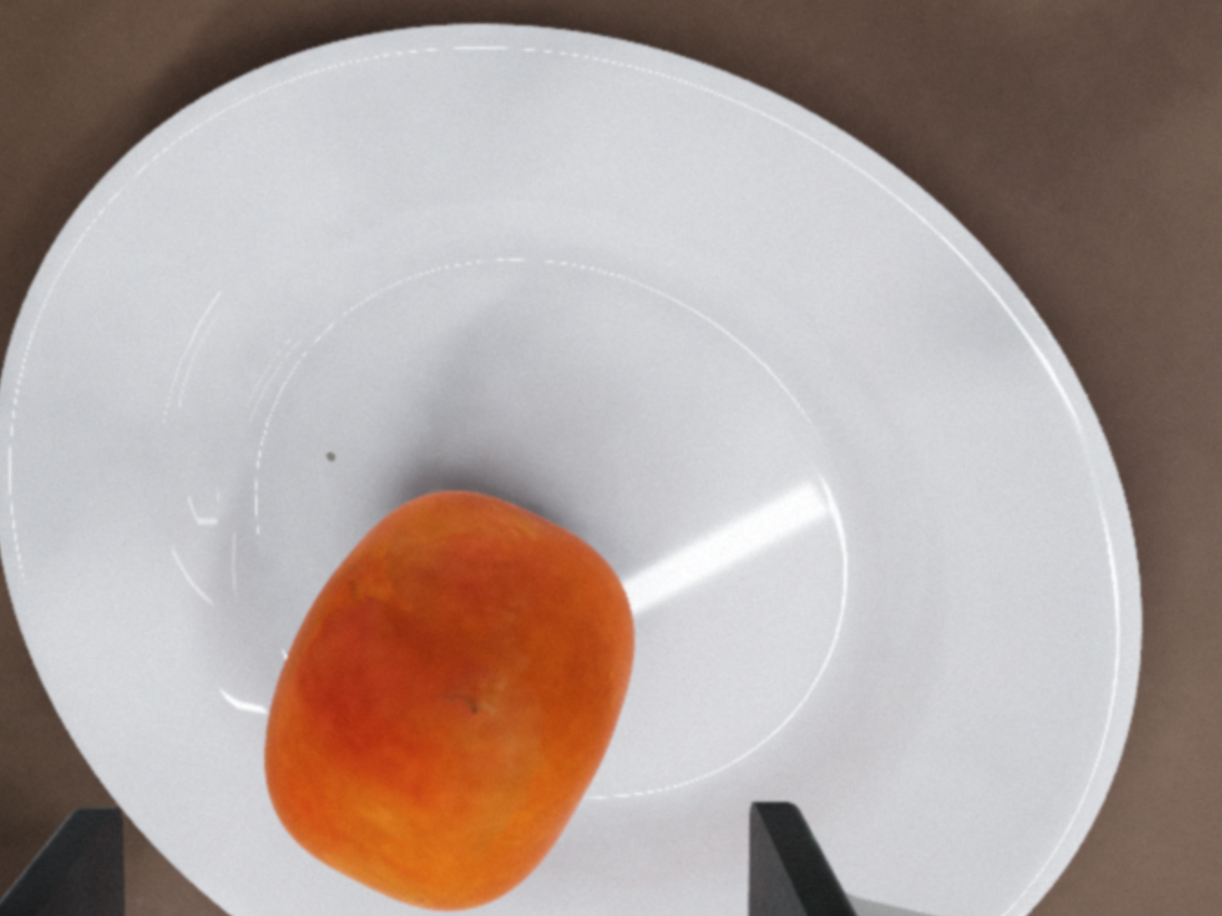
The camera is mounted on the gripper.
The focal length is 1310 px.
Input: Verify: width of the orange fruit > 3 cm?
Output: Yes
Input: Need depth of the orange fruit from the camera. In centimeters, please. Round it.
Output: Around 22 cm
